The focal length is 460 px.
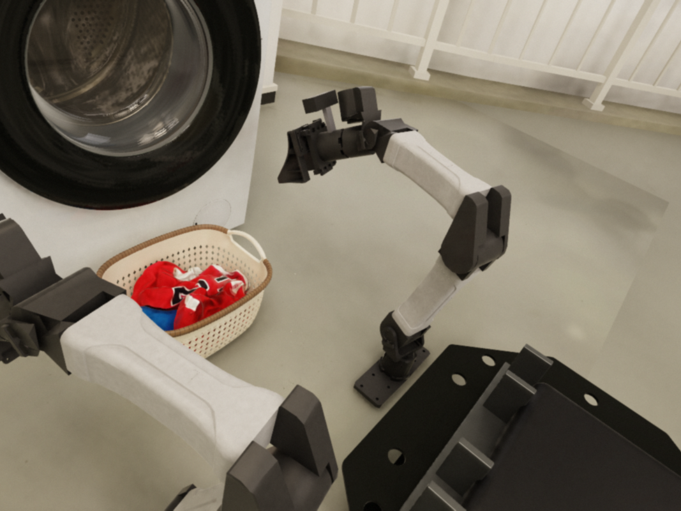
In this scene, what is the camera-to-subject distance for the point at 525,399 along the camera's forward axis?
2.293 feet

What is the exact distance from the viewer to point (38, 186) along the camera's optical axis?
0.710 meters

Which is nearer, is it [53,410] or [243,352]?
[53,410]

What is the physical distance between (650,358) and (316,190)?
105.4cm

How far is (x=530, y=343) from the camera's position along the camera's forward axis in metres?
1.147

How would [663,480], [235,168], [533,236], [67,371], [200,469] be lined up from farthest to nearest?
[533,236], [235,168], [200,469], [663,480], [67,371]

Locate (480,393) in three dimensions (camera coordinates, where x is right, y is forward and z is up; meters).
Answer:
(0.242, 0.790, -0.237)

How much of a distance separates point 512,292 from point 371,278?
0.412 m

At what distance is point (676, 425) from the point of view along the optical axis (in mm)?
1042

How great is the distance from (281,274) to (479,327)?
51.3 cm

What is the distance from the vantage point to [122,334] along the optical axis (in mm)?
385

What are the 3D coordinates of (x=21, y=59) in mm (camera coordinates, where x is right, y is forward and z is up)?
(-423, 621, 261)

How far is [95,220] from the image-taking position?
0.859 metres

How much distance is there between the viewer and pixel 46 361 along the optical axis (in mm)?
843

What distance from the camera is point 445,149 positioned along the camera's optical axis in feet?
6.414

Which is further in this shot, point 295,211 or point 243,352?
point 295,211

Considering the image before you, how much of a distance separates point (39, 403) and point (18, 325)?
1.648ft

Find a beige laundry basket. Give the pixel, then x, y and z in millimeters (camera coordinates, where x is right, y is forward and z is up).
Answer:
[176,241], at (-338, 959, 30)
